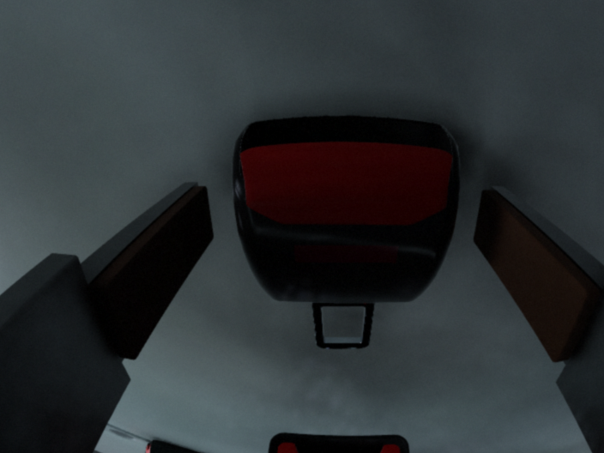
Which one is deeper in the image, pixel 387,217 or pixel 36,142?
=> pixel 36,142
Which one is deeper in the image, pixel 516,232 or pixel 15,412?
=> pixel 516,232
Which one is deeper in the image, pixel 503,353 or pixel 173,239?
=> pixel 503,353
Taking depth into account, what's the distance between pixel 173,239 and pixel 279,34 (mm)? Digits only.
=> 51
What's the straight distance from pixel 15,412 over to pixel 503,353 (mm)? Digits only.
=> 196
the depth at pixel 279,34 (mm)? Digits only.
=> 70
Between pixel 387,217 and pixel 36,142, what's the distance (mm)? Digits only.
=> 117
